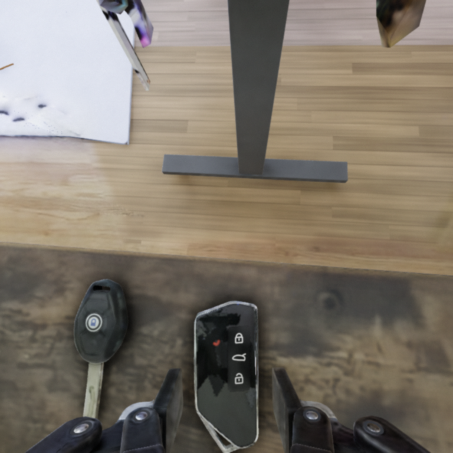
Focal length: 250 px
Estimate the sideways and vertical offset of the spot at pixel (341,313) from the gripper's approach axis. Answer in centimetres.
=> Right: 7.0 centimetres / up: 3.3 centimetres.
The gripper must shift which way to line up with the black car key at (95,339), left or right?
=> Left.
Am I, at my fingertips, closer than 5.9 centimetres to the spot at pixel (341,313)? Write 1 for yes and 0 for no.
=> 0
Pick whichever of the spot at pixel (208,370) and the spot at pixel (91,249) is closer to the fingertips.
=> The spot at pixel (208,370).
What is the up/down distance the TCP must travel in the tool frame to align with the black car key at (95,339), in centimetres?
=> Up: 1.8 centimetres.
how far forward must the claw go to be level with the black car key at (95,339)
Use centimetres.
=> About 1.4 centimetres.
